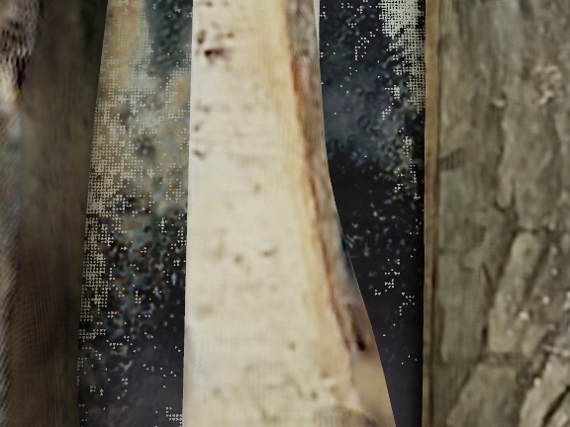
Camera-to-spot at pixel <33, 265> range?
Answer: Roughly 0.251 m.
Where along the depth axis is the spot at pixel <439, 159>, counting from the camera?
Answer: Roughly 0.303 m.
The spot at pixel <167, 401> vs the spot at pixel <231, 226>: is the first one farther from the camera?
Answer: Yes.
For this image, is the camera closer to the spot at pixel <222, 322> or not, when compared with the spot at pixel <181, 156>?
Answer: Yes.
